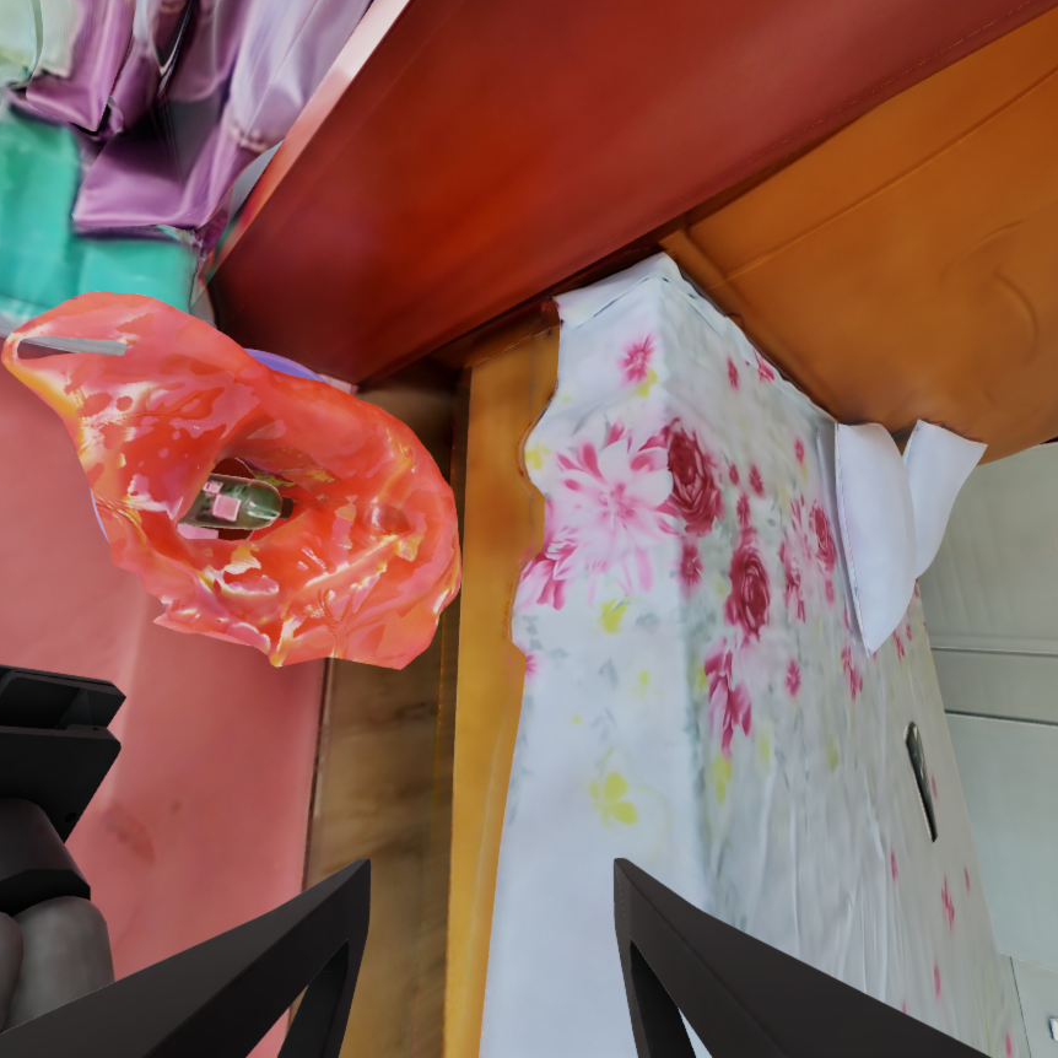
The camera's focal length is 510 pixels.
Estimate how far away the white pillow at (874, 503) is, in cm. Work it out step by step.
True size ≈ 42.6 cm
Edge pixels: (863, 424), (893, 631)
Size in the image = √((893 - 863)² + (631 - 424)²) = 209 px
Depth = focal length × true size / size in the image = 510 × 42.6 / 209 = 104.0 cm
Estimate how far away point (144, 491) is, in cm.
43.2
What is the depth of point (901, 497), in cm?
108.8
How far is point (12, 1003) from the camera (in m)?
0.146
